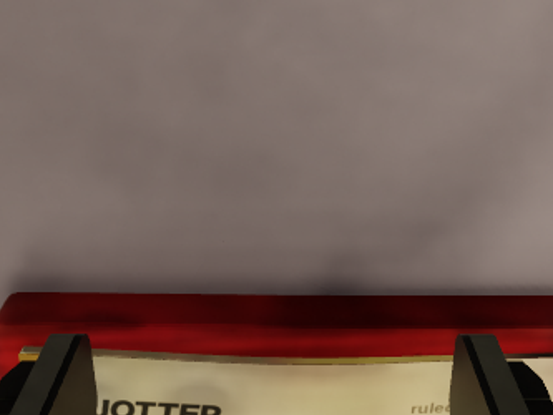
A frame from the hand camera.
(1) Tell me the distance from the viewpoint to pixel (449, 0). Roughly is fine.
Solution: 16 centimetres
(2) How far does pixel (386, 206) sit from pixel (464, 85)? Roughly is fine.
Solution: 4 centimetres
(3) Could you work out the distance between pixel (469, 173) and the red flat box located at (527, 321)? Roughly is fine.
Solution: 4 centimetres
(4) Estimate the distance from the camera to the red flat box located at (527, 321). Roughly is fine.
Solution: 19 centimetres
